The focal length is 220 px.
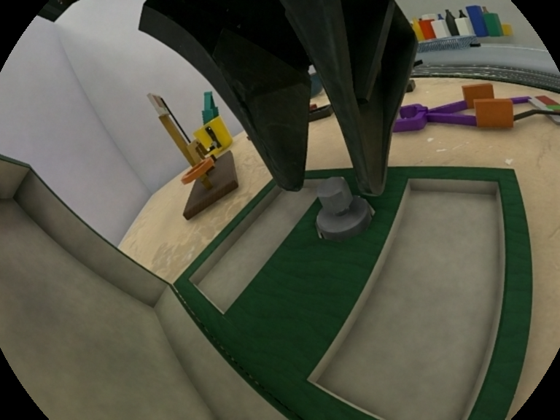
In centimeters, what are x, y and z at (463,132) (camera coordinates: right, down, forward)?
(15.2, -6.4, 12.4)

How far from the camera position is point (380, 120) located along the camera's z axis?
0.236 feet

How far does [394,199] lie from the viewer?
0.300 ft

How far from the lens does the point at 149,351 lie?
2.55 inches

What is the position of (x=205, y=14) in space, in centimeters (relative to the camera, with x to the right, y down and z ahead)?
(-3.5, -9.1, 6.6)

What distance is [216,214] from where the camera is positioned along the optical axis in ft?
0.74

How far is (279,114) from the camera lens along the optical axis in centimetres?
9.6

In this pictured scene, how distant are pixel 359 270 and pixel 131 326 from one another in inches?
4.09

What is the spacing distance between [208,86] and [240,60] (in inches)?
27.07

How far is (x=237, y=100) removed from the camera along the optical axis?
83 mm

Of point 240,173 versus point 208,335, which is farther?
point 240,173

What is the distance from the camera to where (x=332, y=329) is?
0.06m

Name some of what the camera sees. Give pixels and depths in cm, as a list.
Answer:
- balance (214, 176): 31.0 cm

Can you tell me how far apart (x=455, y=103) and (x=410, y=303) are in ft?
0.68

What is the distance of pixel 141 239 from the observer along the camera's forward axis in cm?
31.9

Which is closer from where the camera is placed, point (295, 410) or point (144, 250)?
point (295, 410)

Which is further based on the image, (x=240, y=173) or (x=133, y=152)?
(x=133, y=152)

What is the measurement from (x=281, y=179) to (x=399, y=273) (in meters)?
0.07
